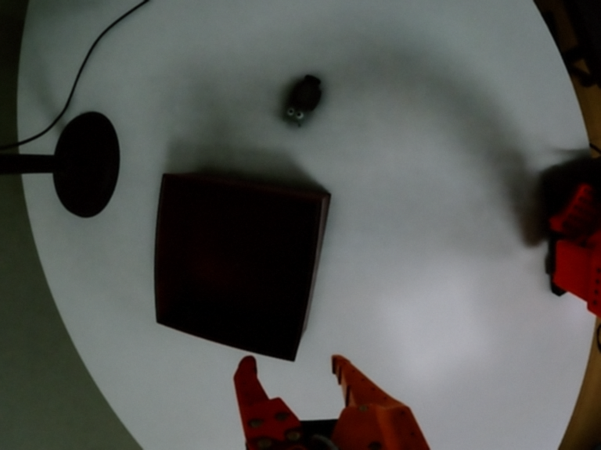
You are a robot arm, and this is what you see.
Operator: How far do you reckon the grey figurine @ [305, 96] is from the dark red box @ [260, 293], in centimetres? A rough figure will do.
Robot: 17 cm
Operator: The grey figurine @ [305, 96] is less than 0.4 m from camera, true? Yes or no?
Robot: yes
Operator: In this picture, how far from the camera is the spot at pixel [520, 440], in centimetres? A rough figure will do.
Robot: 23 cm
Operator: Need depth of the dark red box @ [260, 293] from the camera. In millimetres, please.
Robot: 234 mm
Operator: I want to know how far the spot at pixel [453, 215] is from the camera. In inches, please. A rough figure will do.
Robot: 8 in
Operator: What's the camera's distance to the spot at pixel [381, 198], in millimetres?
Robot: 212 mm
